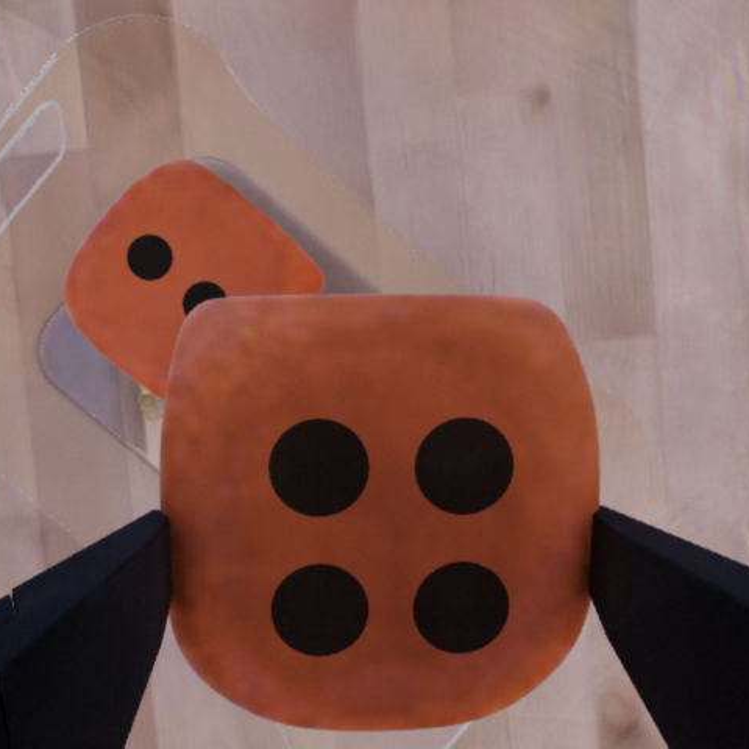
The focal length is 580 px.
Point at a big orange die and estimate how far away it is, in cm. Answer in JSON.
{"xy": [340, 493], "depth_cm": 9.9}
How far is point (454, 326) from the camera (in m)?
0.098
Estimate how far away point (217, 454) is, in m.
0.098
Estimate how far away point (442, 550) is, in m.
0.101
